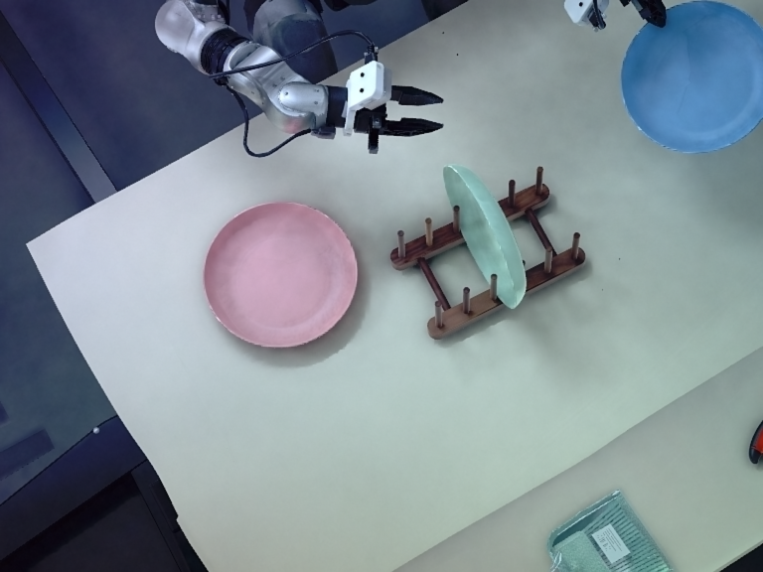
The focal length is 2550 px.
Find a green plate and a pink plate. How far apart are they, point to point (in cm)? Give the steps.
Green plate: at (498, 235), depth: about 296.3 cm
Pink plate: at (281, 263), depth: about 316.1 cm
Gap in the image plane: about 26.2 cm
Depth gap = 316.1 - 296.3 = 19.8 cm
Total distance = sqrt(gap in the image plane^2 + depth gap^2) = sqrt(26.2^2 + 19.8^2) = 32.8 cm
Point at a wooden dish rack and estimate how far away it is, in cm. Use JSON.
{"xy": [462, 313], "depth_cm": 311.8}
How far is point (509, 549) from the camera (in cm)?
303.9
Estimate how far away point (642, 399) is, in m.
3.093
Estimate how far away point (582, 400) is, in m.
3.095
